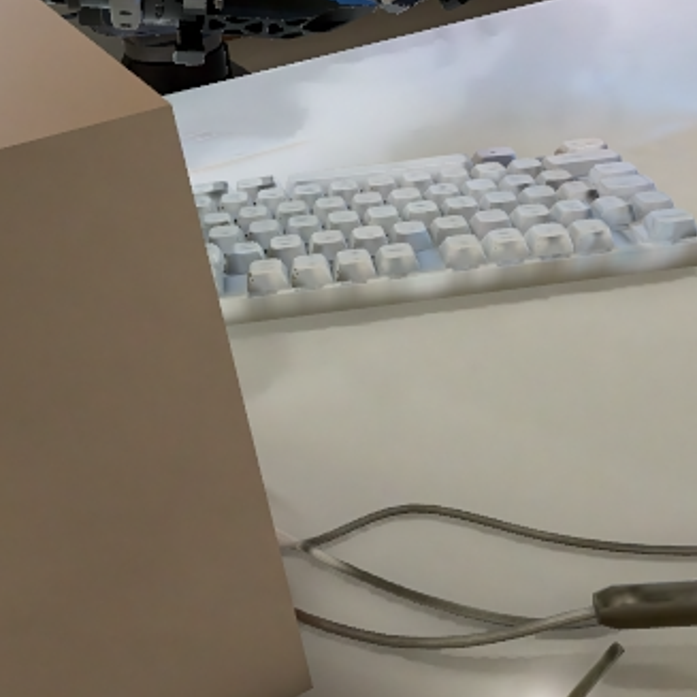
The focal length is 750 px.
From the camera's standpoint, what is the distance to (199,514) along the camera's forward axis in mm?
156

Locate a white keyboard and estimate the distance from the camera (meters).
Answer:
(297, 261), 0.326 meters

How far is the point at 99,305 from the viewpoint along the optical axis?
128 mm

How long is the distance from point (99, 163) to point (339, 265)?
206 millimetres

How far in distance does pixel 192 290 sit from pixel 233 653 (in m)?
0.10

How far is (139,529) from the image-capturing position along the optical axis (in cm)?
15.0

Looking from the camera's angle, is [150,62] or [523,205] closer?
[523,205]

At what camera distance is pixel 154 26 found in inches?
23.56

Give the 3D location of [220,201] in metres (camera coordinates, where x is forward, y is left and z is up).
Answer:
(0.388, 0.066, 0.075)

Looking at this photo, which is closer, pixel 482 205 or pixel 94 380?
pixel 94 380

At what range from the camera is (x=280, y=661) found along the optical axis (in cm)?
18.7

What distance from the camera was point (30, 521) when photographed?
0.14 metres

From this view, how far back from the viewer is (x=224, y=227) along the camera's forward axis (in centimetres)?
36.0

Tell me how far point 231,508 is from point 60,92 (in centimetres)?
8.7

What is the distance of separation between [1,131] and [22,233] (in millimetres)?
16

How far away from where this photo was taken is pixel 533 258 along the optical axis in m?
0.33

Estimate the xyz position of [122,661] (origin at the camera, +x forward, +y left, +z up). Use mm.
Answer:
(162, 50, -70)

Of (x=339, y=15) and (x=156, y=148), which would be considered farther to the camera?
(x=339, y=15)
